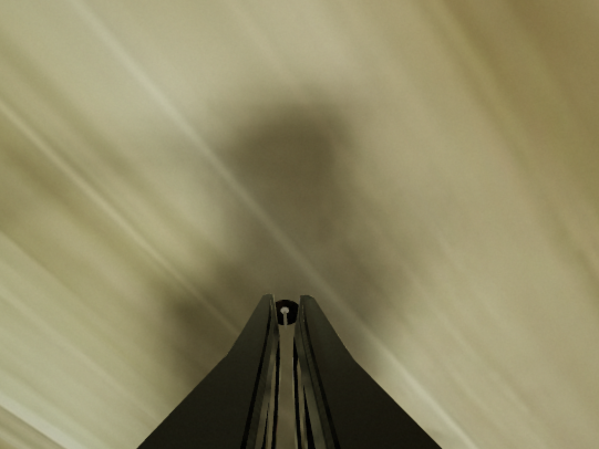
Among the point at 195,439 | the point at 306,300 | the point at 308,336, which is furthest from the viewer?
the point at 306,300

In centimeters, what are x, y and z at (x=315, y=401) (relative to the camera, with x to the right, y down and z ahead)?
(0.2, 3.0, 5.2)

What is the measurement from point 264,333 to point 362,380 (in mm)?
25

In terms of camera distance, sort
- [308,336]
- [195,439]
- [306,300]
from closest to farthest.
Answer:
[195,439], [308,336], [306,300]

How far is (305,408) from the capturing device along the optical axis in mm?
81

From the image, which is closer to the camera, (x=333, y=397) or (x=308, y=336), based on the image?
(x=333, y=397)

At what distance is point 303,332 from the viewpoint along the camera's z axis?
2.92 inches

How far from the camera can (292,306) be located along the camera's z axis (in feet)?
0.320

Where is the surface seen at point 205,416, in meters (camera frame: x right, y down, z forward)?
(-0.014, 0.029, 0.046)

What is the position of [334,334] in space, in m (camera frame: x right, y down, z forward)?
(0.008, 0.026, 0.074)

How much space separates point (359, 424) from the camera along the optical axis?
4.7 centimetres

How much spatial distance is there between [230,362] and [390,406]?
1.15 inches

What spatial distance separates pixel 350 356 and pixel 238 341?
0.024 meters

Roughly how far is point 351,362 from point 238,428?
2.6cm

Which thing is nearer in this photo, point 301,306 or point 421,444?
point 421,444

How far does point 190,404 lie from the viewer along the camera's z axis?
0.049 m

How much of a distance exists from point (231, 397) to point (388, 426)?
24mm

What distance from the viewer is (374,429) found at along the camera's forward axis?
4.6 cm

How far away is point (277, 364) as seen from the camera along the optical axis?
3.45 inches

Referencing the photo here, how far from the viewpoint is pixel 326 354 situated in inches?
2.57

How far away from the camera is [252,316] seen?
8.0 centimetres

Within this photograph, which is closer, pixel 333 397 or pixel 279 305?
pixel 333 397
